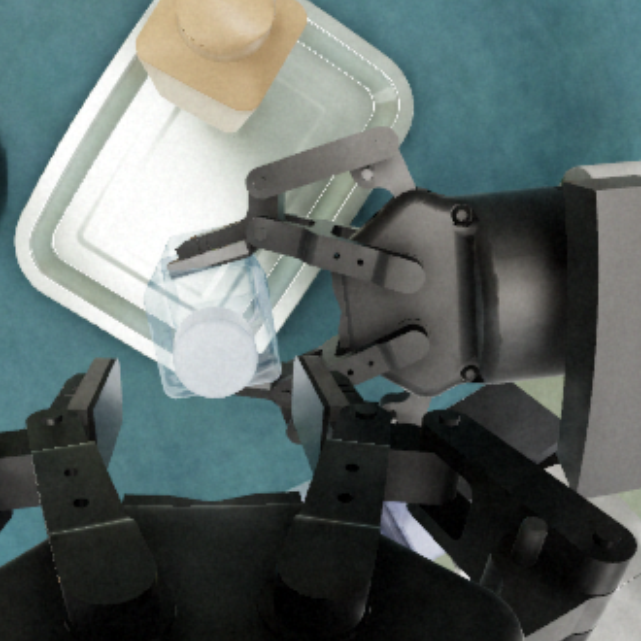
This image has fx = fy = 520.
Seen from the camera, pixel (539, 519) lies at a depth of 7.9 cm.
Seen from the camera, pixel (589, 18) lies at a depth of 34.2 cm.
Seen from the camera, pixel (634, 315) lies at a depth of 12.1 cm.
